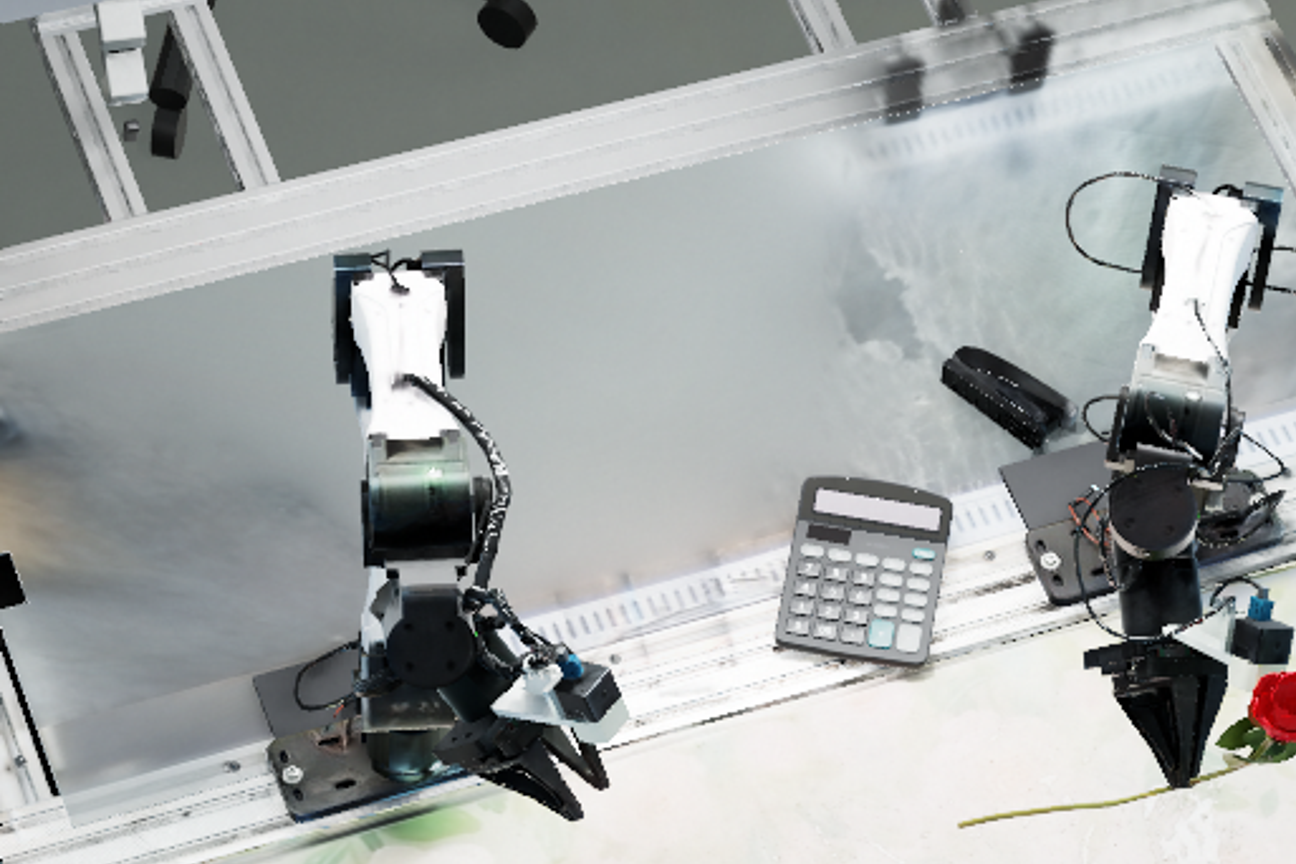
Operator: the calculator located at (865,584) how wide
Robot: 0.4 ft
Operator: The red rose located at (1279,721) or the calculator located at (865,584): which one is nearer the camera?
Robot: the red rose
